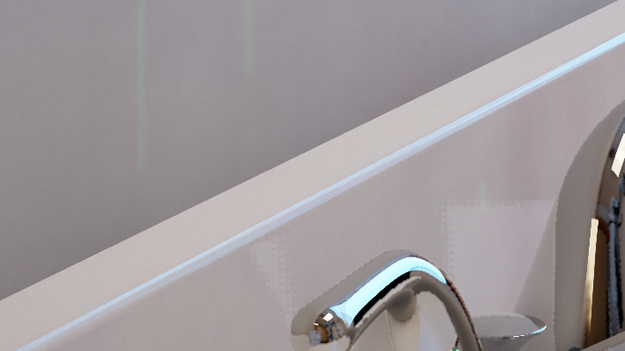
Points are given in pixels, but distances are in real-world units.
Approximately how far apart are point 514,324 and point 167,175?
7.9cm

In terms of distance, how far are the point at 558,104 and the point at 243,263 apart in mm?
184

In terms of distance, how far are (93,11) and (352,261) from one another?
0.082 meters

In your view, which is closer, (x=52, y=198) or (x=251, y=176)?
(x=52, y=198)

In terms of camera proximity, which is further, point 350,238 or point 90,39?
point 350,238

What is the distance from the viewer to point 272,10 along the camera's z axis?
2.006 feet

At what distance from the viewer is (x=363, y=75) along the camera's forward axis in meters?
0.662

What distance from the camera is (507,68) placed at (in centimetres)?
70.0

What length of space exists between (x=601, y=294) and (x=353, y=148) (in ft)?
0.228

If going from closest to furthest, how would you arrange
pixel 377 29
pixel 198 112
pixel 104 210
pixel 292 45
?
1. pixel 104 210
2. pixel 198 112
3. pixel 292 45
4. pixel 377 29

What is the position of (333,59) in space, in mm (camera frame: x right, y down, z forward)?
(5, -25, 645)

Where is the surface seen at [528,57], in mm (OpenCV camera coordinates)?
(53, -29, 715)

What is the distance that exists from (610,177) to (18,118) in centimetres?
12.5

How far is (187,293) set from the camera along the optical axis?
513mm

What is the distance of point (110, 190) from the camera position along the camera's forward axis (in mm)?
548

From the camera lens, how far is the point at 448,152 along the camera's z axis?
0.632m

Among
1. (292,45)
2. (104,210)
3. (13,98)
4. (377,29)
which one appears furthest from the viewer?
(377,29)

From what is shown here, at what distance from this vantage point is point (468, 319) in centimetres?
48.1

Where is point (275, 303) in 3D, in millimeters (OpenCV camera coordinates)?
(-7, 24, 548)

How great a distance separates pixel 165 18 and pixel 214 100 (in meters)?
0.030

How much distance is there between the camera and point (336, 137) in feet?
2.034

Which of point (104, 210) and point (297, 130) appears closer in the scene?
point (104, 210)

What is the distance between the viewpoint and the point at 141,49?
21.85 inches
